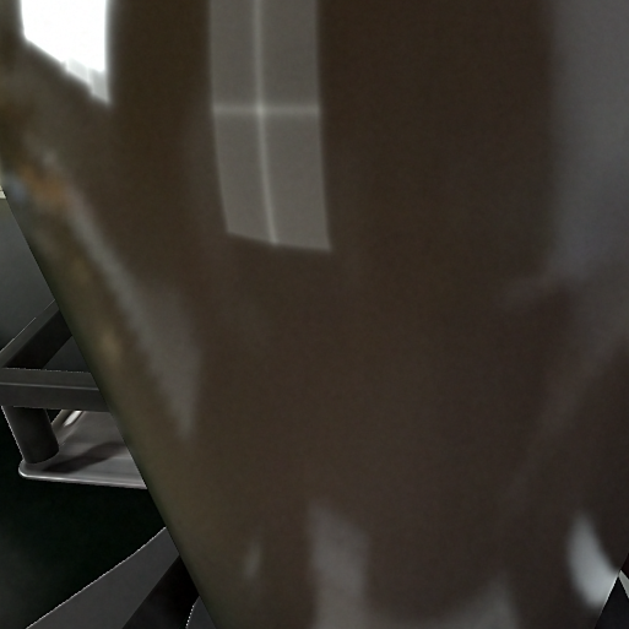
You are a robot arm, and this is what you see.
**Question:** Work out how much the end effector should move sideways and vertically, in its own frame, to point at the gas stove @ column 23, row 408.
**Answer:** Left: 0.162 m / down: 0.062 m

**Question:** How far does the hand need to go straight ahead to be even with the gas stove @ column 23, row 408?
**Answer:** Approximately 0.110 m

